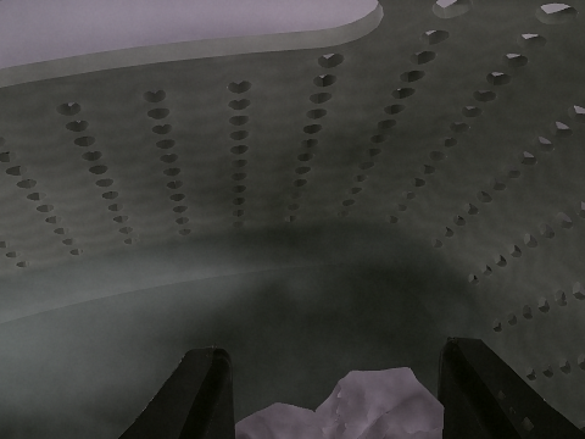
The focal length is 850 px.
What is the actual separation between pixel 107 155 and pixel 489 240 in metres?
0.068

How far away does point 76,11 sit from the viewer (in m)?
0.175

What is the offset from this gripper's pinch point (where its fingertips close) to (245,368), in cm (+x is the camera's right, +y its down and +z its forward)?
(-1.5, 0.4, 4.5)

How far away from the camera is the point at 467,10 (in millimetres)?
88

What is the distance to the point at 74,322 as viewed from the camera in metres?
0.164

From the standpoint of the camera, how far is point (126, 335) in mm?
164

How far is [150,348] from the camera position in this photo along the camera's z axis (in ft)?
0.539

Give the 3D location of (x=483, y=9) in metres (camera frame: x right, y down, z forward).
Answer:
(0.020, -0.022, 0.087)

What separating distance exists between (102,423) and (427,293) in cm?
6.8

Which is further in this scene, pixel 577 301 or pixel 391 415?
pixel 577 301

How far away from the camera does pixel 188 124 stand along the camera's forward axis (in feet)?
0.373

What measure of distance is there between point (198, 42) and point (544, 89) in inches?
1.72

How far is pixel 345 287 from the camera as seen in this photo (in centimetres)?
16.9

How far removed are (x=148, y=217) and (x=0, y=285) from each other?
35 mm

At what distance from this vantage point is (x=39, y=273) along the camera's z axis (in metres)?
0.161

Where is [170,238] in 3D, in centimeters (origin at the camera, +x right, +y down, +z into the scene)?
(-2.3, 0.4, 15.9)

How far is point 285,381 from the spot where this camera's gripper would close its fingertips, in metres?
0.046

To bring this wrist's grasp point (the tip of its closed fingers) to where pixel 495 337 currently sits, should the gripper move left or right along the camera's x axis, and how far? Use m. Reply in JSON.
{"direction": "right", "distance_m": 0.033}

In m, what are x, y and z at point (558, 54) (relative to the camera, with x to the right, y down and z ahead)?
(0.030, -0.019, 0.097)

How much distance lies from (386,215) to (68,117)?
73mm

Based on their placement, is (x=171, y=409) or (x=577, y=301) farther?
(x=577, y=301)

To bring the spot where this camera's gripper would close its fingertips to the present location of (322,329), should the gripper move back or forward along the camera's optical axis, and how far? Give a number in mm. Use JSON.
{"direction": "forward", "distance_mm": 47}

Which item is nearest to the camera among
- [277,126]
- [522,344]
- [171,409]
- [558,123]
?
[171,409]

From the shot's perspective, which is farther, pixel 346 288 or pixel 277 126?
pixel 346 288

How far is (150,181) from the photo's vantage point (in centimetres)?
13.2

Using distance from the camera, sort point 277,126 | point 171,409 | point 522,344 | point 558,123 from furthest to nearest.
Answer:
1. point 558,123
2. point 522,344
3. point 277,126
4. point 171,409

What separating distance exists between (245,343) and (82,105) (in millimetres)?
76
